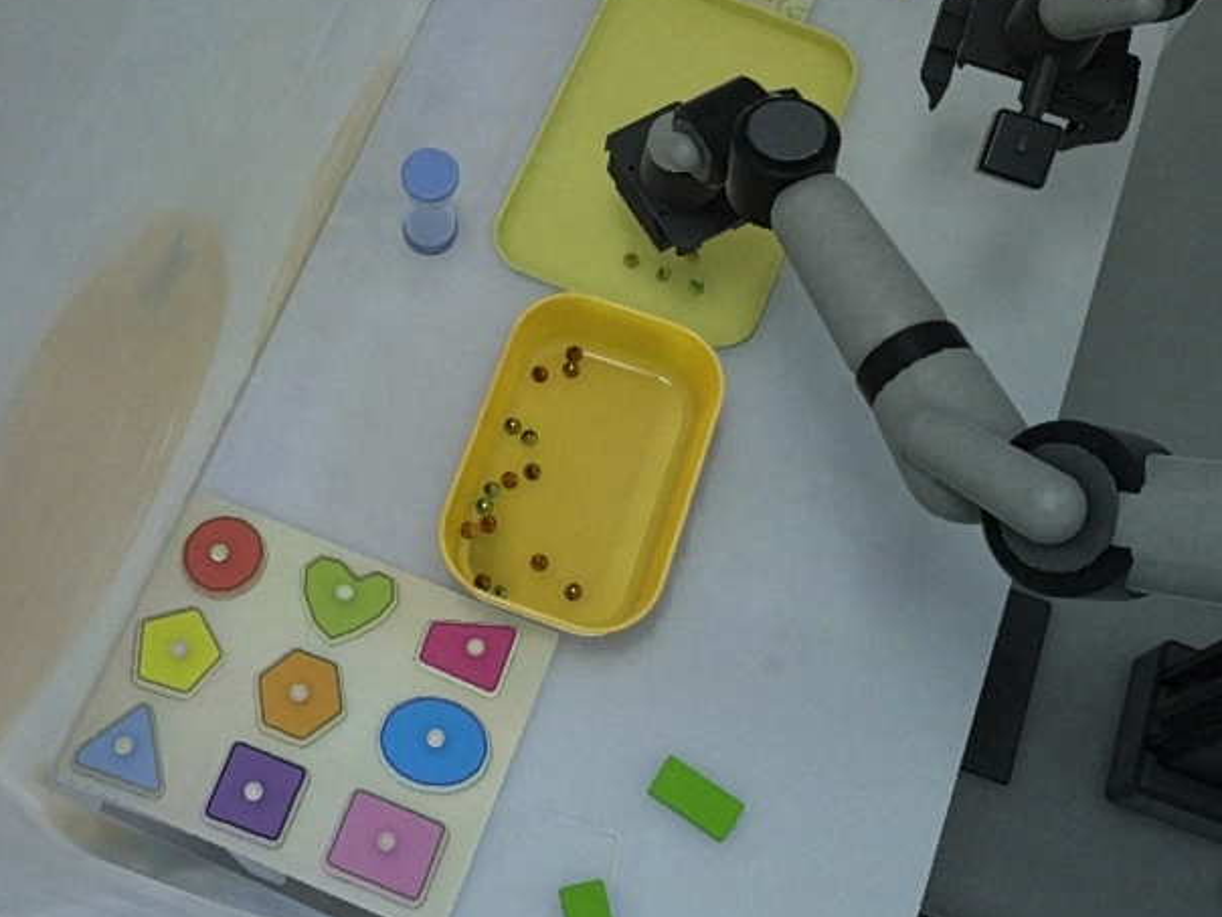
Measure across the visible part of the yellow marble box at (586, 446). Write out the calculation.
Actual size ≈ 23.0 cm
Edges: (530, 617), (633, 307)
Size in pixels = √((633 - 530)² + (617 - 307)²) = 327 px
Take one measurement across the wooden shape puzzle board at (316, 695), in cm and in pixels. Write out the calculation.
Actual size ≈ 21.4 cm
Edges: (247, 858), (374, 560)
Size in pixels = √((374 - 247)² + (858 - 560)²) = 324 px
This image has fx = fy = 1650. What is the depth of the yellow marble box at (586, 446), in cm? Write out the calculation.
Distance = focal length · actual size / size in pixels = 1650 · 23.0 / 327 = 116.1 cm
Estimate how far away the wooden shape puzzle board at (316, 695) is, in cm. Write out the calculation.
Distance = focal length · actual size / size in pixels = 1650 · 21.4 / 324 = 109.0 cm
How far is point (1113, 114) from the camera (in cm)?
106.6
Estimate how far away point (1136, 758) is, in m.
1.590
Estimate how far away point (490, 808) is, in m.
1.094
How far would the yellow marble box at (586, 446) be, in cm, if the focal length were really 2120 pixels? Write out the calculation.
Distance = focal length · actual size / size in pixels = 2120 · 23.0 / 327 = 149.1 cm
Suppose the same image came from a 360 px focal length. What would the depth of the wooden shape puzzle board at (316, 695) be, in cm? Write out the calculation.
Distance = focal length · actual size / size in pixels = 360 · 21.4 / 324 = 23.8 cm
